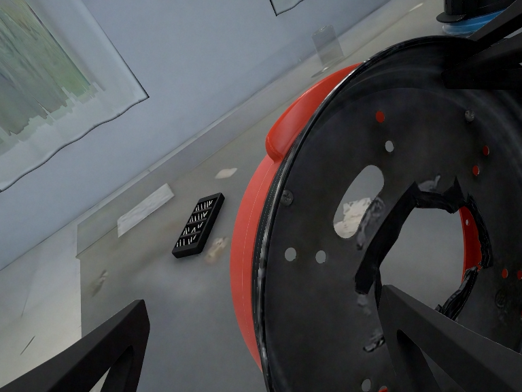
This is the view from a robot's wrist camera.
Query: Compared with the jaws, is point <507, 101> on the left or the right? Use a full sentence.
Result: Compared with the jaws, point <507, 101> is off to the right.
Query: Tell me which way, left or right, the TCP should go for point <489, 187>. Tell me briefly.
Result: Point <489, 187> lies to the gripper's right.
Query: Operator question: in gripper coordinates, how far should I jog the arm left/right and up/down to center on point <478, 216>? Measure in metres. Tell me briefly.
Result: The gripper should go 0.141 m right and 0.015 m down.
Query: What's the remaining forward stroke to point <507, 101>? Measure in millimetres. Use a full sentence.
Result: The approach-axis offset between the TCP and point <507, 101> is 113 mm.
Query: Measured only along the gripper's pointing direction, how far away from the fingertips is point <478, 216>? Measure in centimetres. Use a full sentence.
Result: The forward offset of point <478, 216> from the gripper's fingertips along the gripper's axis is 9.0 cm.
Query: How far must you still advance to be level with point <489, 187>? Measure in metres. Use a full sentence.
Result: Counting only the direction the gripper points, point <489, 187> is ahead of the jaw tips by 0.103 m.
